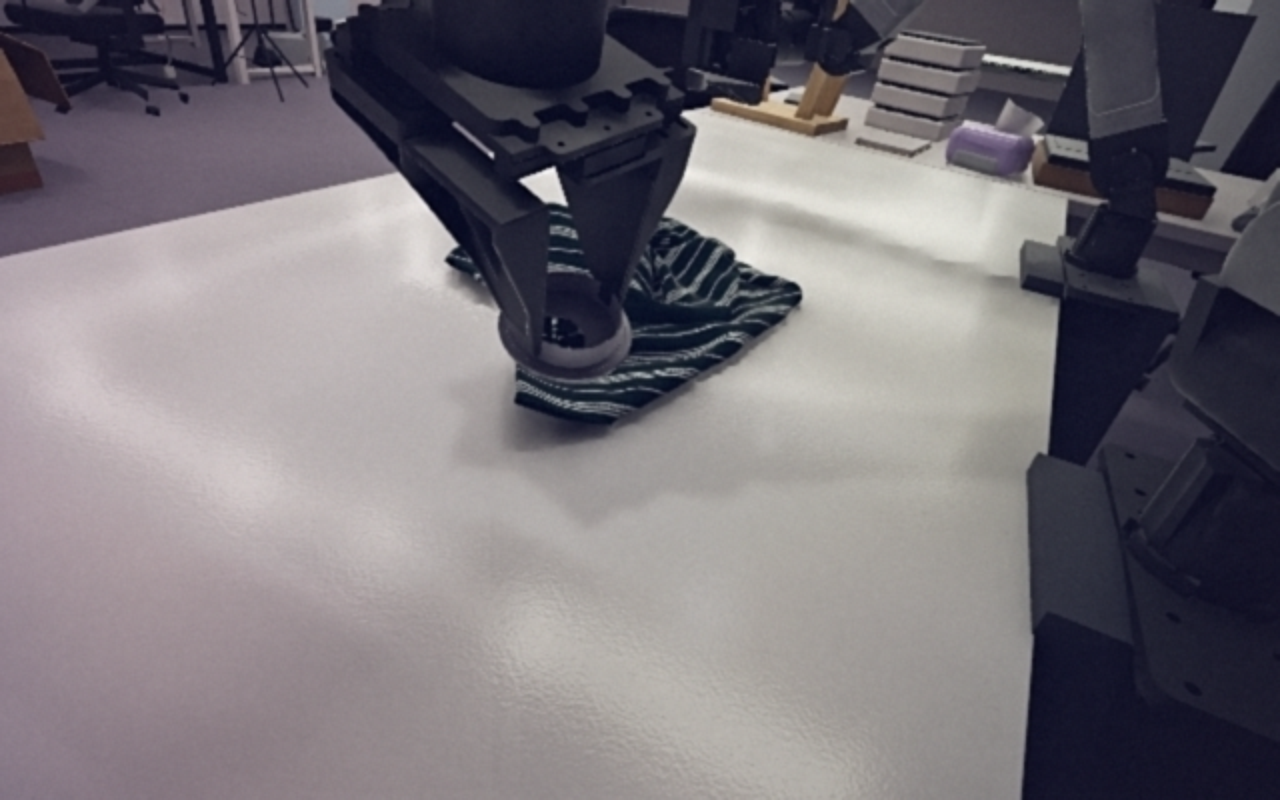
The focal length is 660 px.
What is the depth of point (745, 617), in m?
0.295
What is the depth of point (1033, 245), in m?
0.779
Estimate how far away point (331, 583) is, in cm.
28.3
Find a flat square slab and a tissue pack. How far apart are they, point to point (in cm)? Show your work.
Flat square slab: pixel (909, 143), depth ≈ 126.2 cm
Tissue pack: pixel (969, 151), depth ≈ 116.1 cm
Offset across the image ≈ 8.3 cm
Depth offset = 126.2 − 116.1 = 10.1 cm
Straight-line distance = √(offset across the image² + depth offset²) = √(8.3² + 10.1²) = 13.1 cm
